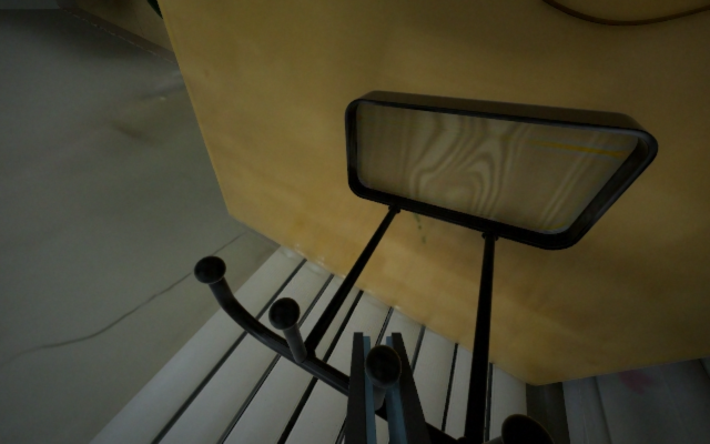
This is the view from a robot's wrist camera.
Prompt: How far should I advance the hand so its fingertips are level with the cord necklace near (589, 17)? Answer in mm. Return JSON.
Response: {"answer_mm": 134}

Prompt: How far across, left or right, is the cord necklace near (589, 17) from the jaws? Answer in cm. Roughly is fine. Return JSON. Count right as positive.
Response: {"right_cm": 15}

